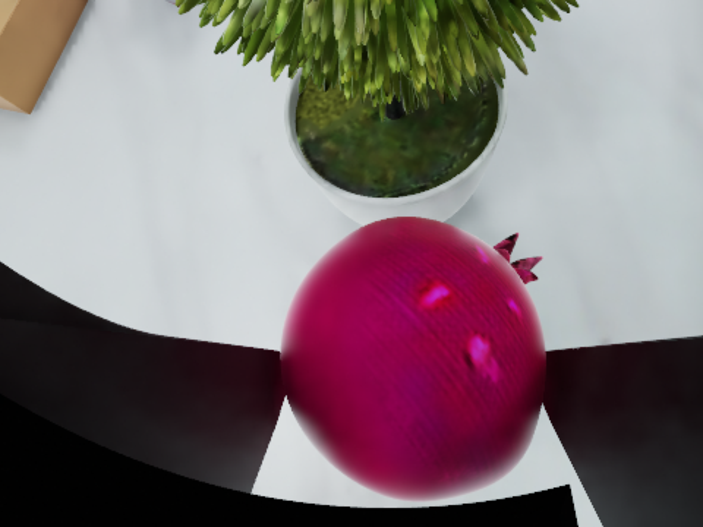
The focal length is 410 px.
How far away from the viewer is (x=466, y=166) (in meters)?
0.17

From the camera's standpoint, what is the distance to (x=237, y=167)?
28.1 cm

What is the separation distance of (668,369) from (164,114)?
1.067 ft

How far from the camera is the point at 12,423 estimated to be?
0.01 m

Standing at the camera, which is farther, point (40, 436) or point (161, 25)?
point (161, 25)

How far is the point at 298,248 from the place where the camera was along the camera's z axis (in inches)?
10.15

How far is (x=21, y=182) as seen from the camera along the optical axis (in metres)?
0.31

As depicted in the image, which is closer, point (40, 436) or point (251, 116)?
point (40, 436)

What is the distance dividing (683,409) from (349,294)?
0.206 feet

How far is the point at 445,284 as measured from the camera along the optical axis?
0.292 ft

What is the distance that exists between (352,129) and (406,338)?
4.98 inches

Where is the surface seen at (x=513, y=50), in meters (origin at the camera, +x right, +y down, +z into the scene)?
(0.040, -0.052, 0.097)

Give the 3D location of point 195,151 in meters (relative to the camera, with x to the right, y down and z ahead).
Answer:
(-0.104, -0.076, 0.290)

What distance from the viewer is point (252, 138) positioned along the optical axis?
0.932 ft

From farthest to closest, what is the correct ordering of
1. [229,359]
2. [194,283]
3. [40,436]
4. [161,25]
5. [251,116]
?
1. [161,25]
2. [251,116]
3. [194,283]
4. [229,359]
5. [40,436]

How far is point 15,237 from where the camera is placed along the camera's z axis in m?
0.30

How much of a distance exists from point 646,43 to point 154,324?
1.169 ft
